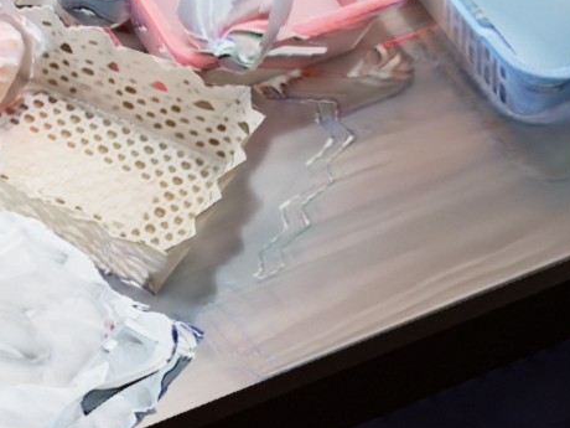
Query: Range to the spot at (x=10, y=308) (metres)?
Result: approximately 2.04 m
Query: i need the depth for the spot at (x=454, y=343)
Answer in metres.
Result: approximately 3.00 m
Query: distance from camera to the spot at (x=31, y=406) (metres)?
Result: approximately 1.96 m
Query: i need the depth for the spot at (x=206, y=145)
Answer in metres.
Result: approximately 2.31 m
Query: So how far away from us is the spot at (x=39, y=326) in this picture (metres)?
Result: approximately 2.05 m
